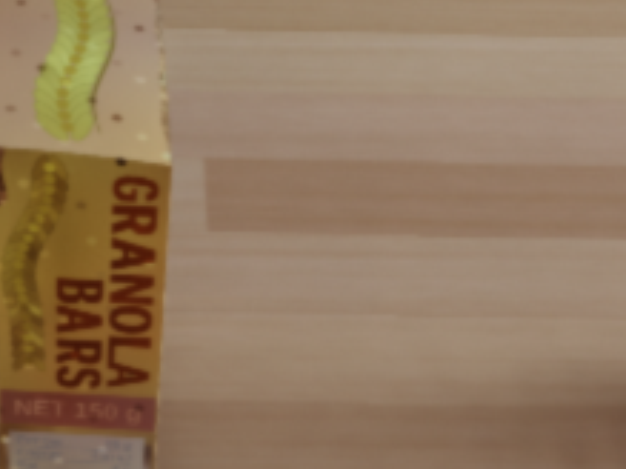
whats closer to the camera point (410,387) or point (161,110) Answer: point (161,110)
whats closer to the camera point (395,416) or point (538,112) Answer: point (395,416)
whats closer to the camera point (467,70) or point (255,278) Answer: point (255,278)
